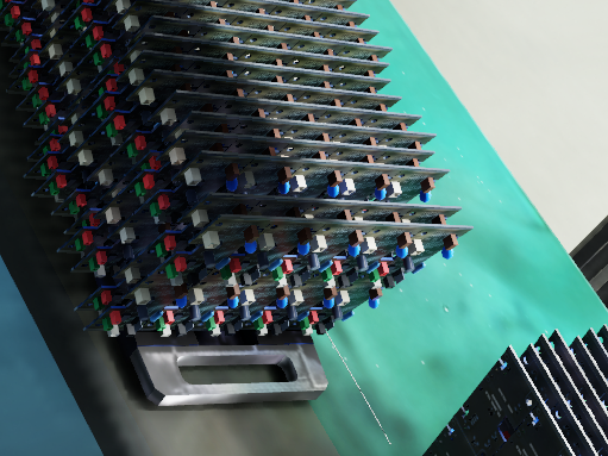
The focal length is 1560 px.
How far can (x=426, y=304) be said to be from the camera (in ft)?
4.079

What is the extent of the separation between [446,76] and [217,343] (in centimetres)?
188.5

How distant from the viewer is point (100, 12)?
3.445 feet

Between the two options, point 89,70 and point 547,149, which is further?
point 547,149

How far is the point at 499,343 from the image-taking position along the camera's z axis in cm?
126.0

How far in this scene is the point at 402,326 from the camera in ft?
3.970

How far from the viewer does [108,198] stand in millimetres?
1023

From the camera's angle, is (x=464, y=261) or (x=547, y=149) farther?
(x=547, y=149)

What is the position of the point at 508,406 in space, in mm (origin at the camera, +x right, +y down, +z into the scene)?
(126, 110, 966)

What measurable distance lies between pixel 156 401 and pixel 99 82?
211 millimetres

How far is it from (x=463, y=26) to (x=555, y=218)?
0.480m

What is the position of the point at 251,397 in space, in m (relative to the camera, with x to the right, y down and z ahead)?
(-0.035, 0.114, 1.056)

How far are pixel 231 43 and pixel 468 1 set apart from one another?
2.183 meters

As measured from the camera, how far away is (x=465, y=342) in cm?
123.8

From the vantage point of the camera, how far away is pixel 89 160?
1.018 metres

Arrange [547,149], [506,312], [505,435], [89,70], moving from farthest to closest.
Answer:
[547,149]
[506,312]
[89,70]
[505,435]

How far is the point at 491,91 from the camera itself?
2.957m
